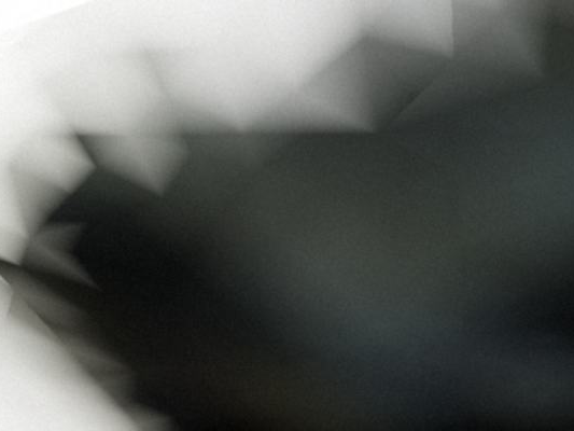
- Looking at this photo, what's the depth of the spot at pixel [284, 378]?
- Somewhere near 600 mm.
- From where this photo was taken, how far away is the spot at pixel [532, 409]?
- Roughly 491 mm.
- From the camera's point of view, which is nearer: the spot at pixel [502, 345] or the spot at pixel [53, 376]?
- I'd say the spot at pixel [502, 345].
